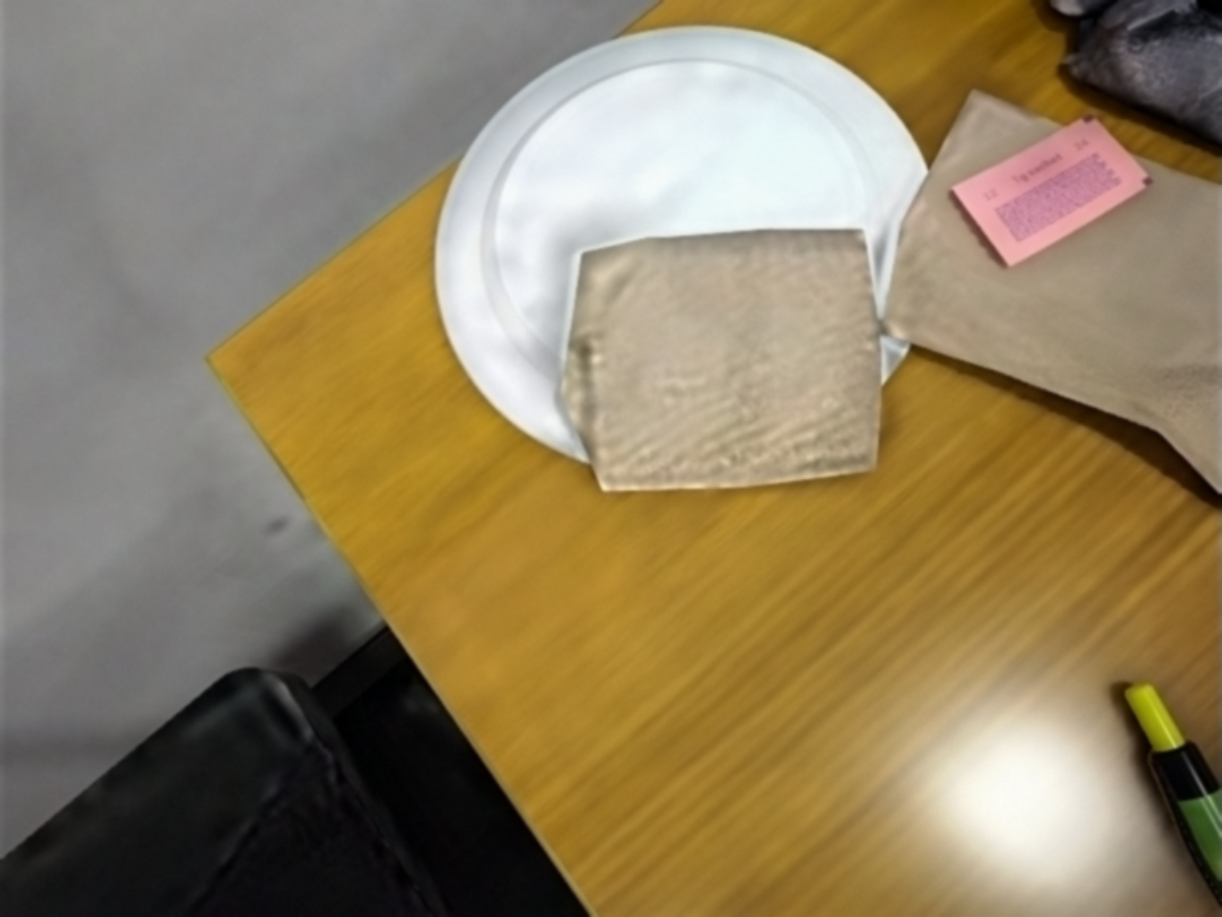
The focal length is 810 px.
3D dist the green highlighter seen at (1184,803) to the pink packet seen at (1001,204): 19.7 cm
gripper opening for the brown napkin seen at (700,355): 10.7 cm
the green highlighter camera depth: 22.6 cm
